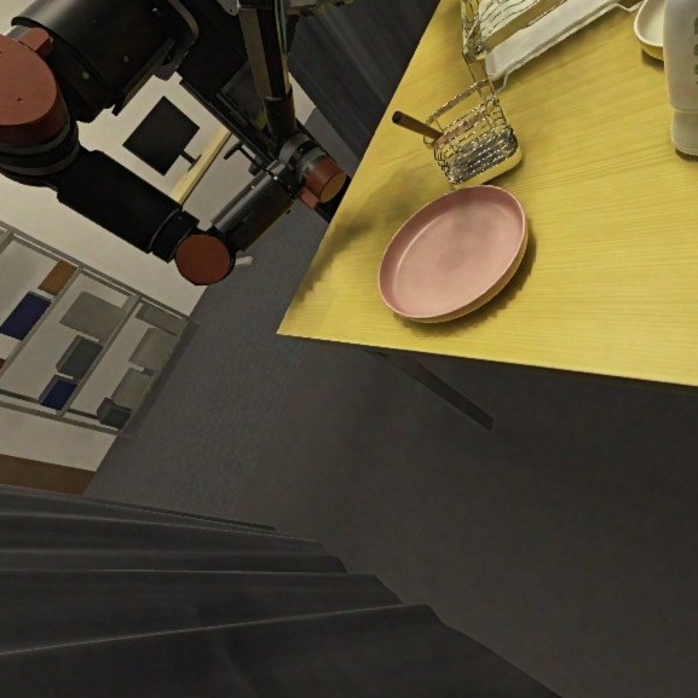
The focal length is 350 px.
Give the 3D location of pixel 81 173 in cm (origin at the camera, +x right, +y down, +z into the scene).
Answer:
(-40.4, -27.6, 51.9)

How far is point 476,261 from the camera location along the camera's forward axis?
0.423 metres

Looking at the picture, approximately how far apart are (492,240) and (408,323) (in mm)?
153

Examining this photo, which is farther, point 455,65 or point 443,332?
point 455,65

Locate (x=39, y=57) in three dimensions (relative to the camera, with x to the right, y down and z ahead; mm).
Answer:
(-388, -374, 411)

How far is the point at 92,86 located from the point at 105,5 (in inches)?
4.52

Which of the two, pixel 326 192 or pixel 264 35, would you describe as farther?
pixel 326 192

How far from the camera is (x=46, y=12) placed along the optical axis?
0.425 metres

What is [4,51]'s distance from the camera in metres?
0.397

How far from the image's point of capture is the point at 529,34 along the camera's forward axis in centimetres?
53.1

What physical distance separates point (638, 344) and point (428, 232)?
30.9 cm

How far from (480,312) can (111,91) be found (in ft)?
2.076

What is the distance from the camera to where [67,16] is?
432 millimetres

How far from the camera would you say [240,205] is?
1.809 feet

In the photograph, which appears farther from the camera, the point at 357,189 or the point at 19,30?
the point at 357,189

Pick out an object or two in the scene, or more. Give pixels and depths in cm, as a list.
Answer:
- plate (416, 273): 48.6 cm
- wire basket (480, 163): 47.7 cm

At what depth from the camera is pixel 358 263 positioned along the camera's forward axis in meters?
0.604

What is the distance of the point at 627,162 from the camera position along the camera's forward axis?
0.341m
